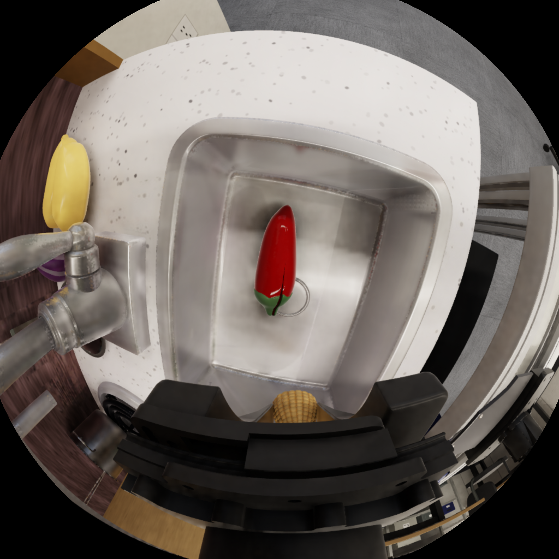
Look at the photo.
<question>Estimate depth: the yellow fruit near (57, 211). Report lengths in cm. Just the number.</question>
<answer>8.3</answer>
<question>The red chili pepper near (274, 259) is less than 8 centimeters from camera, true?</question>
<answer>No.</answer>
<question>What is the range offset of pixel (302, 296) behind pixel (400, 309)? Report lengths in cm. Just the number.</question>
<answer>6.4</answer>
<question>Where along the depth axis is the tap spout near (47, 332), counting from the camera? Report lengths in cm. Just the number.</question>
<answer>5.8</answer>
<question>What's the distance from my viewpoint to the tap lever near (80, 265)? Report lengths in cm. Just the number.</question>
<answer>7.9</answer>
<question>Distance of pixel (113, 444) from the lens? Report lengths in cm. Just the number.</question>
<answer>14.4</answer>
